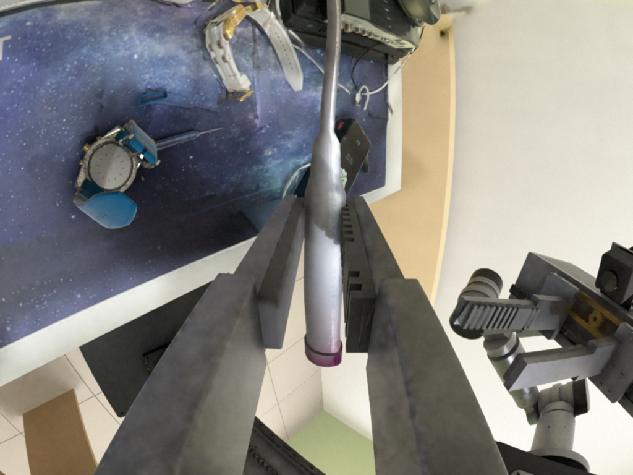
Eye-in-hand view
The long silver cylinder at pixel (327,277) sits 8.8 centimeters from the camera.
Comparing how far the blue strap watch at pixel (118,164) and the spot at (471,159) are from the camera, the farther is the spot at (471,159).
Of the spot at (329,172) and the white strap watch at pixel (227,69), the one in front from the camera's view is the spot at (329,172).
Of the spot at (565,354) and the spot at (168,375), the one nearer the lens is the spot at (168,375).
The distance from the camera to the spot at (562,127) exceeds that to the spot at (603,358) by 54.8 centimeters.
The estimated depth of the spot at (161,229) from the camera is 26.7 centimeters.
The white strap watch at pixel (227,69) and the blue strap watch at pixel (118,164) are 13.8 centimeters apart.
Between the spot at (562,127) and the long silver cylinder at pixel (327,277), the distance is 100.3 centimeters.
